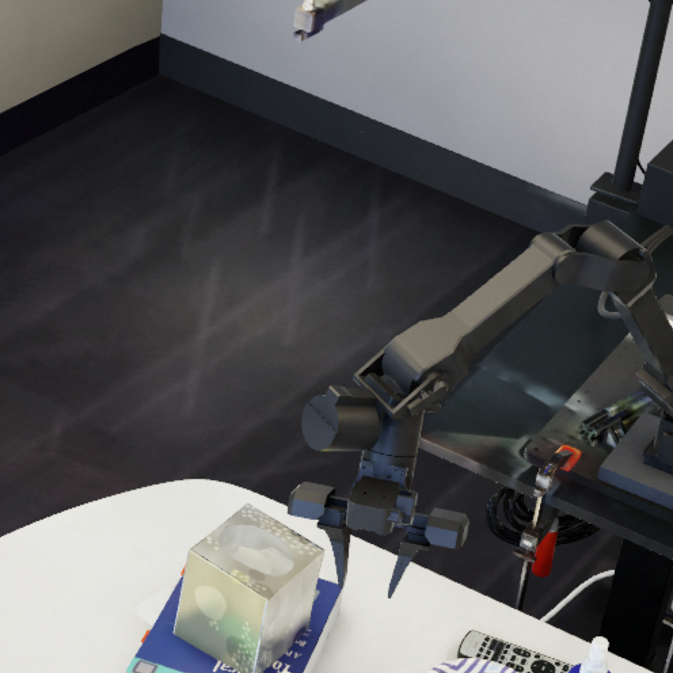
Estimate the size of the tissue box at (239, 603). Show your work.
Physical span ≈ 16.8 cm
Opposite edges: (209, 655), (286, 526)
Span in pixels = √((286 - 209)² + (655 - 526)²) = 150 px
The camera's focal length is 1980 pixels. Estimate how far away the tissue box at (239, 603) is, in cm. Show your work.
Depth = focal length · physical span / span in pixels = 1980 · 16.8 / 150 = 221.8 cm
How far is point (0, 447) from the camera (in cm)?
377.7
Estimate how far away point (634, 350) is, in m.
2.612
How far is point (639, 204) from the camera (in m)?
2.918
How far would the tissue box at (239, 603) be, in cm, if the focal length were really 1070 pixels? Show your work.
Depth = focal length · physical span / span in pixels = 1070 · 16.8 / 150 = 119.8 cm
